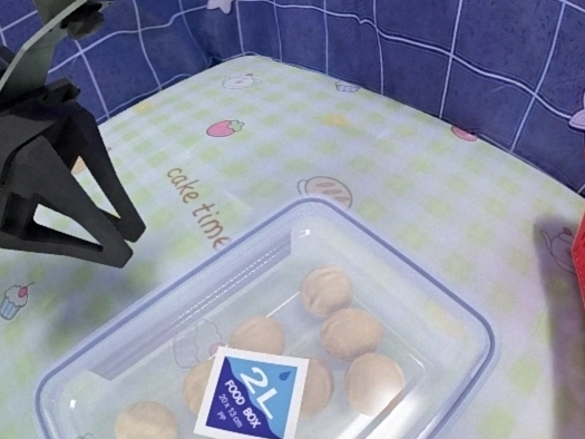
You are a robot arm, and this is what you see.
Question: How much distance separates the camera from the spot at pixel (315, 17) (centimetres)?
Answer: around 43.8 centimetres

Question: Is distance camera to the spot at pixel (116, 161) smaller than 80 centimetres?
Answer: yes

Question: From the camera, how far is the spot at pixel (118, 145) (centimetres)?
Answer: around 40.3 centimetres

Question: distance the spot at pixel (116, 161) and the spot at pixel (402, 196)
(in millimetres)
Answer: around 343 millimetres

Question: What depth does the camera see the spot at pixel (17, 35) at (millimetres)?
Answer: around 287 millimetres

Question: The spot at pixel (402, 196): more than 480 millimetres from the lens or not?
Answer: no

